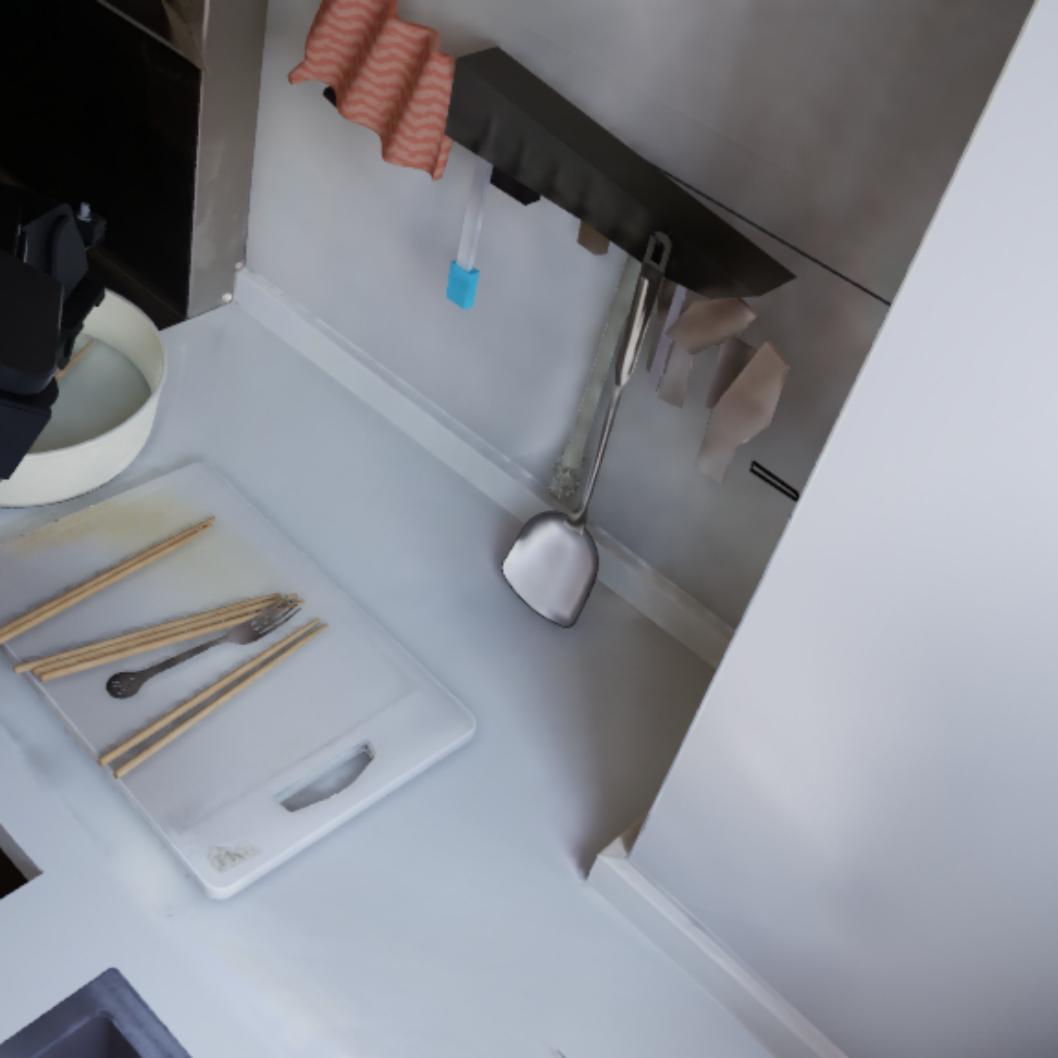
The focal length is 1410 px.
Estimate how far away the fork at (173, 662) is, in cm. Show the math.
Real size ≈ 17.8 cm
Endpoints: (108, 692), (293, 608)
Size in pixels = √((293 − 108)² + (692 − 608)²) = 203 px
Distance from the camera = focal length × real size / size in pixels = 1410 × 17.8 / 203 = 123.6 cm
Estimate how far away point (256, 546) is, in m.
1.295
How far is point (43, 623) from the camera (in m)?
1.189
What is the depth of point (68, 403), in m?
1.380
